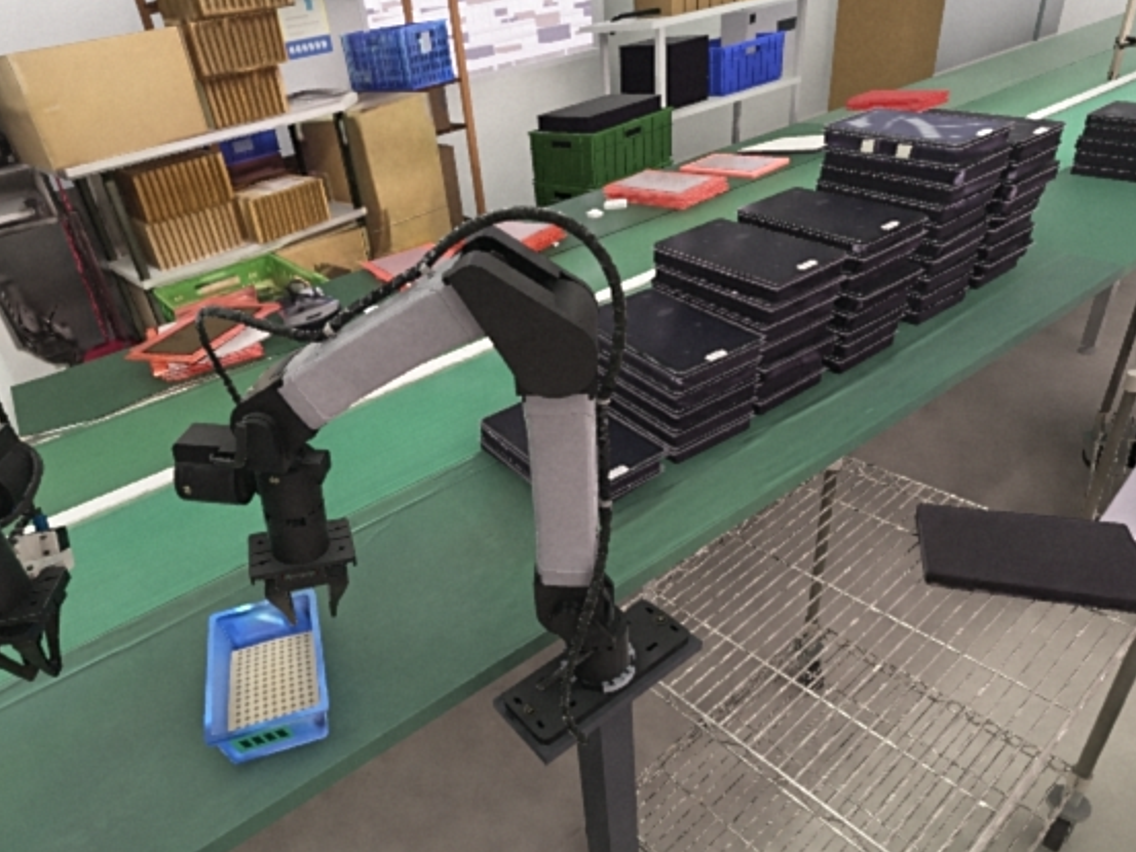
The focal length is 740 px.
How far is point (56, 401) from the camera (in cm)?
156.0
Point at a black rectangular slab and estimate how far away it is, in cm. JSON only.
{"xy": [1032, 547], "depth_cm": 100.5}
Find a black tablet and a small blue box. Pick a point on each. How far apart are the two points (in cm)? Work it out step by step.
Black tablet: pixel (662, 343), depth ~ 104.8 cm
Small blue box: pixel (237, 625), depth ~ 85.5 cm
Difference in the image plane ~ 64.5 cm
Depth difference = 104.8 - 85.5 = 19.3 cm
Total distance = sqrt(difference in the image plane**2 + depth difference**2) = sqrt(64.5**2 + 19.3**2) = 67.3 cm
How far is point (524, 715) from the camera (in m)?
0.71
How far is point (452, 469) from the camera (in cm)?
112.1
